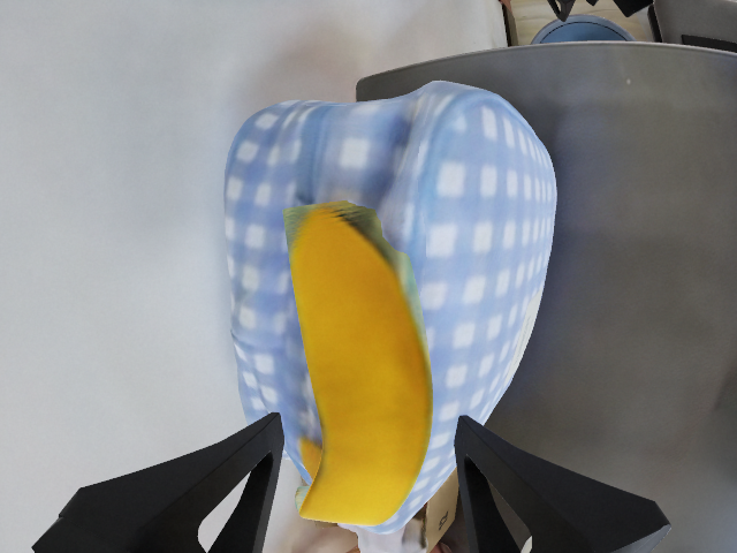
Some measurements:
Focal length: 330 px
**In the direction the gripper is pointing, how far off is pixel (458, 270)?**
Around 18 millimeters.

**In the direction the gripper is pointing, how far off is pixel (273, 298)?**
Around 49 millimeters.

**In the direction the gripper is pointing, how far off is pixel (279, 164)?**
Around 56 millimeters.

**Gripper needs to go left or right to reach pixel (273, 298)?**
Left.

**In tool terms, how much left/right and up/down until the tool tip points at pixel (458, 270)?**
Right 30 millimeters / up 53 millimeters.

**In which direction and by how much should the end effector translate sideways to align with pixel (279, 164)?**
Left 41 millimeters.

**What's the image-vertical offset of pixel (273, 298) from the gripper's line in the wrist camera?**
Up 31 millimeters.

